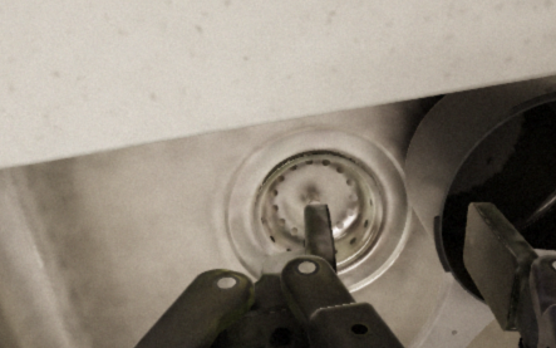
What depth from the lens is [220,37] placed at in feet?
0.479

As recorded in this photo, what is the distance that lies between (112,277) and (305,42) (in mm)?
243

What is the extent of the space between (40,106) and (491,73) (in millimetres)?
128

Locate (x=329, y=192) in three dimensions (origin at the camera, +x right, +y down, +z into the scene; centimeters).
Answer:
(3.5, 1.3, 36.3)

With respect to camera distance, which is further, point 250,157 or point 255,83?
point 250,157

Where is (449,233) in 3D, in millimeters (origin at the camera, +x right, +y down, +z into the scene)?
(107, 37, 335)

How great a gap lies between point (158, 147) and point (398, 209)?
0.151 metres

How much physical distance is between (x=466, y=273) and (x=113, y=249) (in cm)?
20.8

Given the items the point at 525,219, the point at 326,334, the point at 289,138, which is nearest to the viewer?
the point at 326,334

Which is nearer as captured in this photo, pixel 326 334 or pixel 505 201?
pixel 326 334

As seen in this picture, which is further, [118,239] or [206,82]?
[118,239]

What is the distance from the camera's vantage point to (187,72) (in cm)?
14.9

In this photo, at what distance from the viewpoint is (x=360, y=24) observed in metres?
0.147

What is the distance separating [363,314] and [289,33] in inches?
3.19

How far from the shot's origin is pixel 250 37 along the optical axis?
146mm

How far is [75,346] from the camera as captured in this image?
350 millimetres

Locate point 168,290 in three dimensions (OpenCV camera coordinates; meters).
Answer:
(-0.070, 0.075, 0.344)

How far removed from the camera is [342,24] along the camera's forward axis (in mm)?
147

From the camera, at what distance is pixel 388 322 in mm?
362

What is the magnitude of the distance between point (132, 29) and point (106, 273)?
22.8 cm

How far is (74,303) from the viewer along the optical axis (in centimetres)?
34.1

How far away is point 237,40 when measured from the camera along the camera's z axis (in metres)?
0.147

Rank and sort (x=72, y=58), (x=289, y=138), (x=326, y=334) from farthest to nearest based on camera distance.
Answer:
1. (x=289, y=138)
2. (x=72, y=58)
3. (x=326, y=334)
